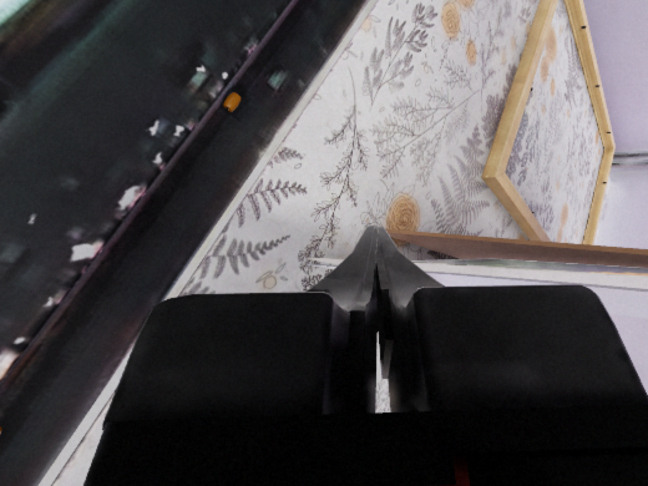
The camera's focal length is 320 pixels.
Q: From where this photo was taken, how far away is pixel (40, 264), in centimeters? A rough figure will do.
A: 14 cm
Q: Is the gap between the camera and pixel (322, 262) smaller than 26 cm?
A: yep
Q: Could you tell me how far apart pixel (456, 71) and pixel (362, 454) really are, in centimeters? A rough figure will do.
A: 31 cm
